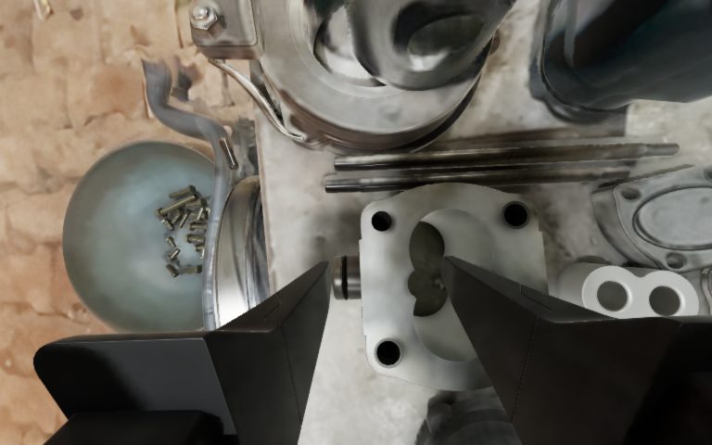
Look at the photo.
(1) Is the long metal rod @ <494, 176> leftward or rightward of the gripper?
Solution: I'm going with right.
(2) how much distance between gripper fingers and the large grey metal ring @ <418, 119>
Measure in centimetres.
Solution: approx 10.9 cm
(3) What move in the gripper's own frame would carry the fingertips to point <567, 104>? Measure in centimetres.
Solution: The hand-frame displacement from the fingertips to point <567, 104> is 15.9 cm right, 8.5 cm up and 12.2 cm forward.
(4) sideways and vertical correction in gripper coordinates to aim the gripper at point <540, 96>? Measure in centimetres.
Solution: The sideways and vertical offset from the gripper's axis to point <540, 96> is 13.7 cm right and 9.1 cm up.
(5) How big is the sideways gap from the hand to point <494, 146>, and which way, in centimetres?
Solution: 9.8 cm right, approximately.
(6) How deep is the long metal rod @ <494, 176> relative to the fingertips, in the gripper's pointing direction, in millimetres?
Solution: Roughly 86 mm.
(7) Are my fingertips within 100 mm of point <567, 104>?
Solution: No.
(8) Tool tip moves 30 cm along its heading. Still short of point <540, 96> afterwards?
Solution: No.
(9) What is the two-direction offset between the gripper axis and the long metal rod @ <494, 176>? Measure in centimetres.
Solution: Move the gripper 9.0 cm right and 3.1 cm up.
